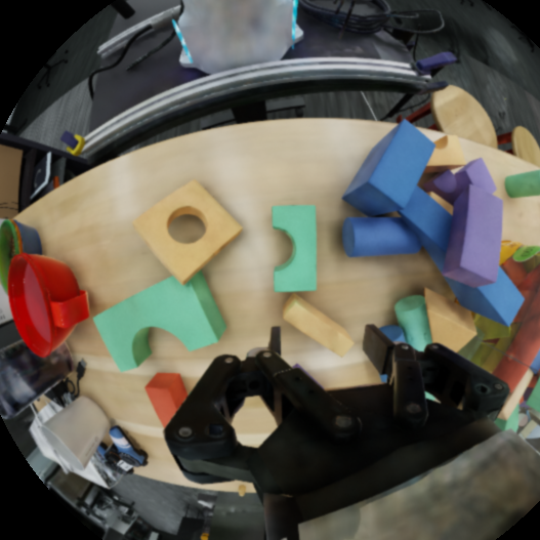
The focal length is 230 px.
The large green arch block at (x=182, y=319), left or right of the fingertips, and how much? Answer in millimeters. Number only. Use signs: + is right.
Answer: -124
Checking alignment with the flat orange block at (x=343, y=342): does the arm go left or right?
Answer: right
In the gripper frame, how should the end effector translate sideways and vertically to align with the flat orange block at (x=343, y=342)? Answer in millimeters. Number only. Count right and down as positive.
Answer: (30, 30)
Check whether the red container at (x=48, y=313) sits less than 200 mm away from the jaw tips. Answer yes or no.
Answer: No
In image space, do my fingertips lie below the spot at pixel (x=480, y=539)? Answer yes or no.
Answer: No
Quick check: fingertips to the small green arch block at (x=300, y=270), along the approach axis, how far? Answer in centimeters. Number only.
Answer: 4.3
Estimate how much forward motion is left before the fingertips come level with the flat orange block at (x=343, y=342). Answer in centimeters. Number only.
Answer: 4.2
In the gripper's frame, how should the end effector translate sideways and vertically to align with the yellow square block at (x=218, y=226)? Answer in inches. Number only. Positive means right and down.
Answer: (-3.4, -3.2)
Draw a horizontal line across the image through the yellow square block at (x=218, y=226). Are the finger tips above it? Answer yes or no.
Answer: No
